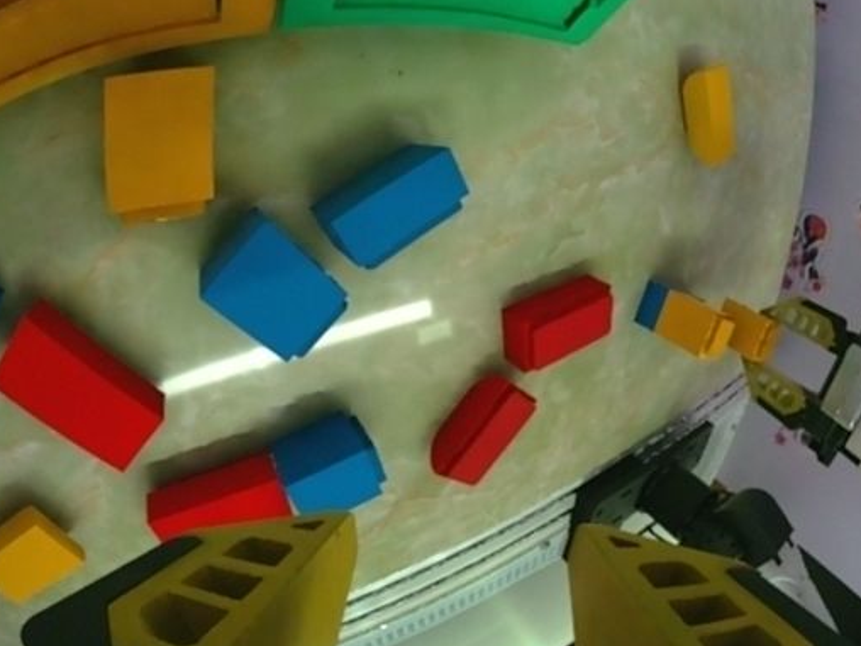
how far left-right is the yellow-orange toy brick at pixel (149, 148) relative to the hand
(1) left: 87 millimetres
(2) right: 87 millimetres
(1) left: 87 millimetres
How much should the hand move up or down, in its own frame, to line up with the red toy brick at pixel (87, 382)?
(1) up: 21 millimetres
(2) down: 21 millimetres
(1) up: 21 millimetres
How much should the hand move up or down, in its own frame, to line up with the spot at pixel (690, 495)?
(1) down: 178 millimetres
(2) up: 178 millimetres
(1) down: 178 millimetres
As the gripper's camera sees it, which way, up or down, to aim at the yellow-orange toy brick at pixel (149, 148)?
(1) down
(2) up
(2) up
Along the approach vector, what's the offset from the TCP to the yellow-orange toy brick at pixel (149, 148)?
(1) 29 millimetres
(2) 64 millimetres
(1) 29 millimetres
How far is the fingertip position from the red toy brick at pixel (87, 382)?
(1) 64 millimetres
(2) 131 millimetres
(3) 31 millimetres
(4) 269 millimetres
(2) 131 millimetres
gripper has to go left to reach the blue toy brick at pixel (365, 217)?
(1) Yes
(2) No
(1) Yes
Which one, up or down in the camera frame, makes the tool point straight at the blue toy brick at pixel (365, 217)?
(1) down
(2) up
(2) up
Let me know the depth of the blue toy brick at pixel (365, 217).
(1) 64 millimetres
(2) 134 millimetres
(2) 134 millimetres
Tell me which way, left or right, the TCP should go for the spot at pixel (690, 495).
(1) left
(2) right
(2) right
